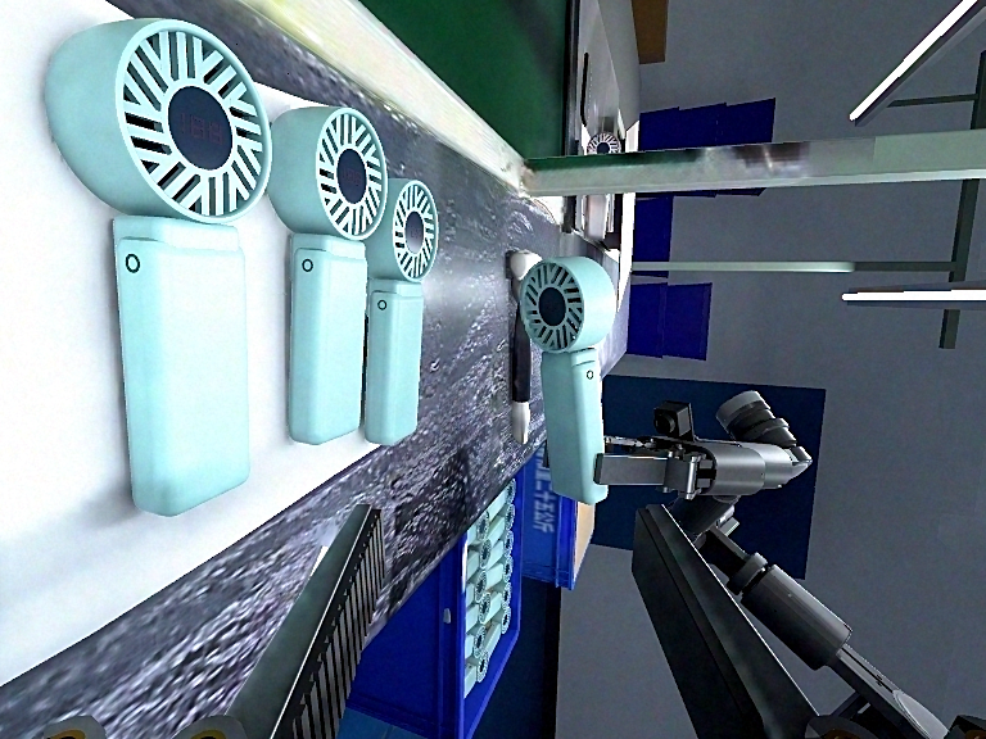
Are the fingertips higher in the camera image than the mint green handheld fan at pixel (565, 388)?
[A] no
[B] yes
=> A
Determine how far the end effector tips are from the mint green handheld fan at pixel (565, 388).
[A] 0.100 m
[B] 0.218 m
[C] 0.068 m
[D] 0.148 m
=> B
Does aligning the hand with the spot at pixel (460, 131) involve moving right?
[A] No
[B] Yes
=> A
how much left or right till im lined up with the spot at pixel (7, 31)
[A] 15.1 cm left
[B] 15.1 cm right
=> A
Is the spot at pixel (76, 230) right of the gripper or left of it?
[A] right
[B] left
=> B
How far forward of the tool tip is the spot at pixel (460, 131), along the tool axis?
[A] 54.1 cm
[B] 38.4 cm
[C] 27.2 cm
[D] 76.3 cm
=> B
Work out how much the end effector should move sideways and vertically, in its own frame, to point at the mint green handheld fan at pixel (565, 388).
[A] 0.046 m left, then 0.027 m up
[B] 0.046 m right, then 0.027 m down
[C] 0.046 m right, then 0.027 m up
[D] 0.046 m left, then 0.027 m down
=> B
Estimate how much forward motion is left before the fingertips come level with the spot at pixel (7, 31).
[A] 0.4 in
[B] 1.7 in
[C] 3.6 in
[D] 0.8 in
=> B
